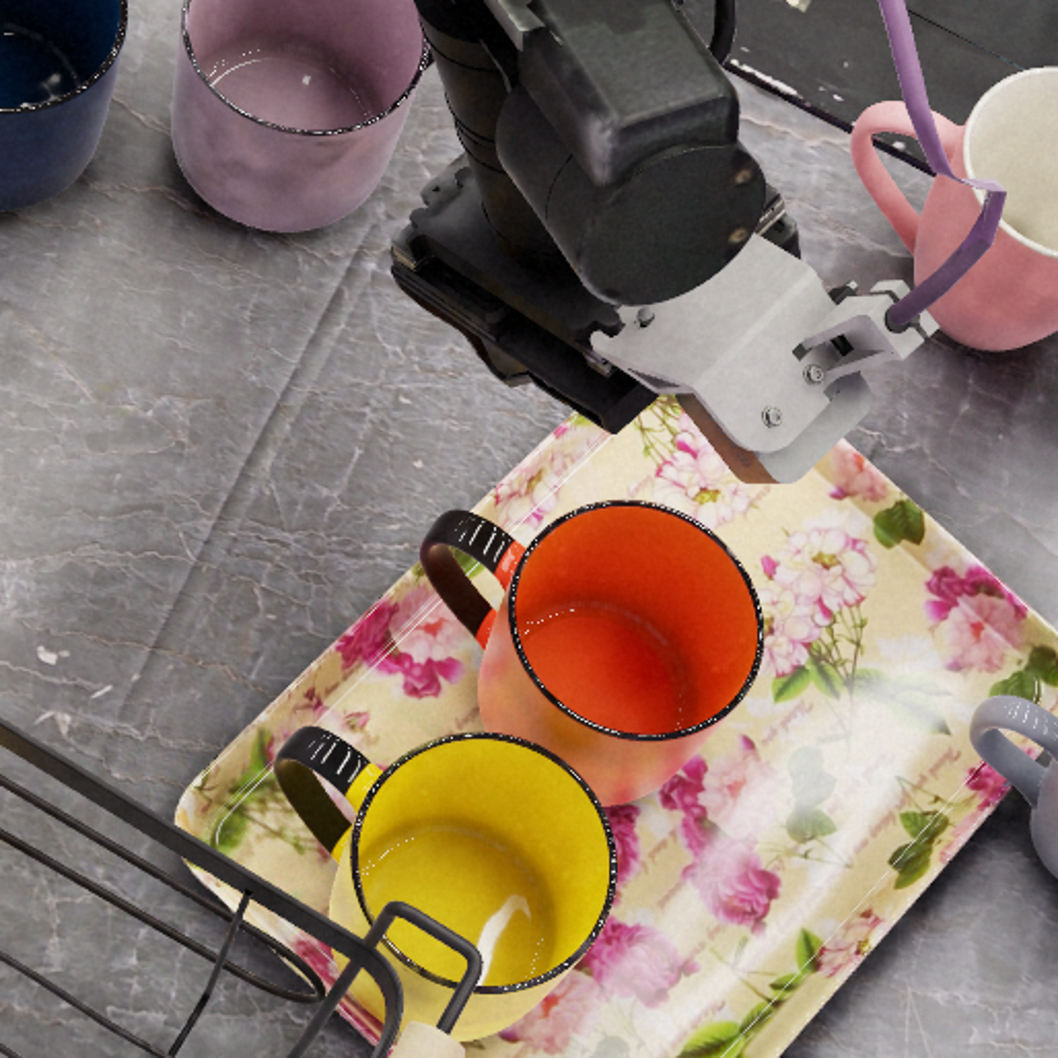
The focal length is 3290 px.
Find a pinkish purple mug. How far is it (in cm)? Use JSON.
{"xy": [315, 77], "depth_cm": 127.3}
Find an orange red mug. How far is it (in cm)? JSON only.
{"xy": [669, 643], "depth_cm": 120.6}
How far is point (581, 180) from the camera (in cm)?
87.3
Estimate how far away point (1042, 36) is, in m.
1.36
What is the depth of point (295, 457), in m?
1.22
